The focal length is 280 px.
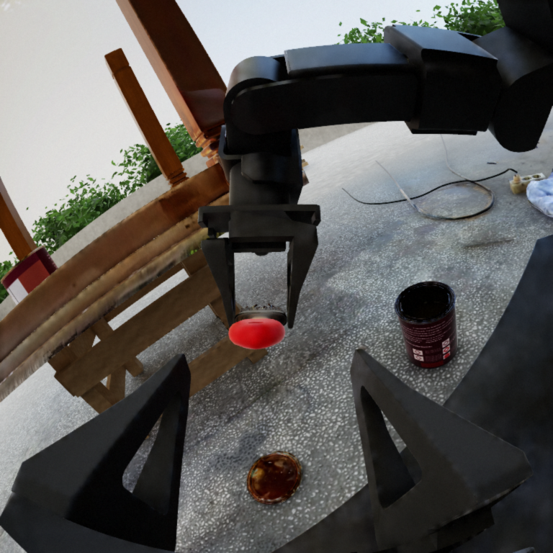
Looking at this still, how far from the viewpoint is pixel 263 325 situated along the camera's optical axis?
121 millimetres

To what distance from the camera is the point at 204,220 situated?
0.220 meters

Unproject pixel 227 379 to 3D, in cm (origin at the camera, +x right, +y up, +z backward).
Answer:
(-12.6, -26.8, -68.4)

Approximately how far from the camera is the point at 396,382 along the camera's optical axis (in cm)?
7.6

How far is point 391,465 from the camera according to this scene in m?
0.078

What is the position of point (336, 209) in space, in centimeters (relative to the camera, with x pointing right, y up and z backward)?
(32.2, 36.1, -144.5)

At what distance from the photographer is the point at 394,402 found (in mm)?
68

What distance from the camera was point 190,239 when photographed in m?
0.368

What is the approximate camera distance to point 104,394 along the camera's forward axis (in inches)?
21.33

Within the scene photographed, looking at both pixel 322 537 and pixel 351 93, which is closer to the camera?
pixel 322 537

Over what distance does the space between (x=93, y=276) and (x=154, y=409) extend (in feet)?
1.173

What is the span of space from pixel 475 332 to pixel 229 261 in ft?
1.615

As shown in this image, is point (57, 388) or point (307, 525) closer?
point (307, 525)

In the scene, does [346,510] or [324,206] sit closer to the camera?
[346,510]

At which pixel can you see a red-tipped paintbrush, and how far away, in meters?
(268, 333), 0.117 meters

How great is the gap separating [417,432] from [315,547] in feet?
0.436

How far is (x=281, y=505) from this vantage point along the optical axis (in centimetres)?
34.3

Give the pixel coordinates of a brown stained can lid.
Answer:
[282, 470]

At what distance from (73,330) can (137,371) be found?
0.691 meters
